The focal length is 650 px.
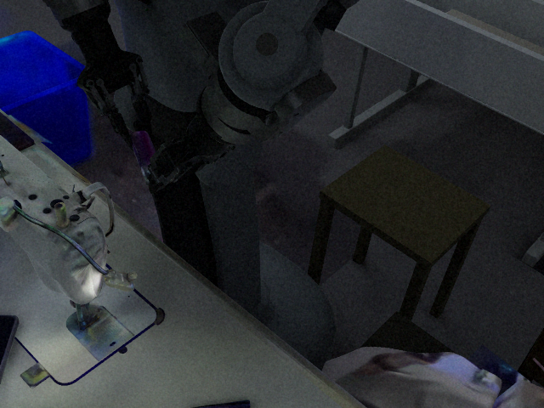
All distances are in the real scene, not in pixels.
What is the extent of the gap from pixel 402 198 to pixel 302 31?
123.5 centimetres

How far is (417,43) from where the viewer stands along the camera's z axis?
2035 millimetres

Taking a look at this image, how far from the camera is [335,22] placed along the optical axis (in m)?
0.58

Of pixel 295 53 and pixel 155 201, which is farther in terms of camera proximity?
pixel 155 201

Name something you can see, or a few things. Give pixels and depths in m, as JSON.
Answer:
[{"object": "wooden stool", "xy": [406, 197], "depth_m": 1.730}]

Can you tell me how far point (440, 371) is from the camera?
122.6 centimetres

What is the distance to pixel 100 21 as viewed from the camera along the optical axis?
0.84 meters

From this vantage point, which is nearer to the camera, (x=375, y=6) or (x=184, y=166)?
(x=184, y=166)

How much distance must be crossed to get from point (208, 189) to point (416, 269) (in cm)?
68.1

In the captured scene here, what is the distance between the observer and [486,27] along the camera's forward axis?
7.104ft

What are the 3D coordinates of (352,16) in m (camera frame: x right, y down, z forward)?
(0.268, -0.625, 2.160)

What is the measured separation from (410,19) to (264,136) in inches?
60.73

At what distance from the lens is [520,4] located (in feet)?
6.89

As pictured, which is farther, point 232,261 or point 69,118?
point 69,118

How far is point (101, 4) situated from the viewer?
837mm

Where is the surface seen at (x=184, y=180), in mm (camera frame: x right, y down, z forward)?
(-158, -42, 1172)

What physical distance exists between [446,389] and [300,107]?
810 mm

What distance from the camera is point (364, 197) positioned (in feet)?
5.63
